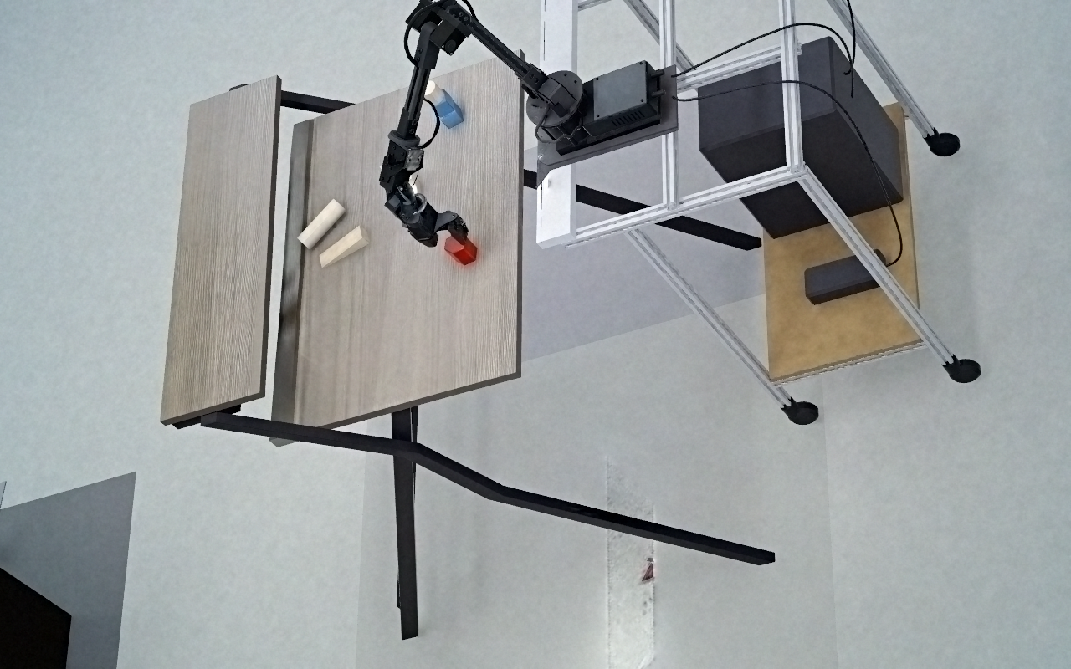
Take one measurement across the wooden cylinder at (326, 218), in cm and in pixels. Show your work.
Real span ≈ 9.1 cm
Endpoints: (303, 244), (340, 204)
Span in pixels = √((340 - 303)² + (244 - 204)²) = 54 px
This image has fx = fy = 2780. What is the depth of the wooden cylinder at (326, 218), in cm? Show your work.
Distance from the camera = focal length · real span / span in pixels = 2780 · 9.1 / 54 = 468.5 cm
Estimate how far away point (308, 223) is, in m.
4.681
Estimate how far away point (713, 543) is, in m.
4.728
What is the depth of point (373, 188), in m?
4.645
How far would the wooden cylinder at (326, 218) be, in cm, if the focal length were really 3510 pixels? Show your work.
Distance from the camera = focal length · real span / span in pixels = 3510 · 9.1 / 54 = 591.5 cm
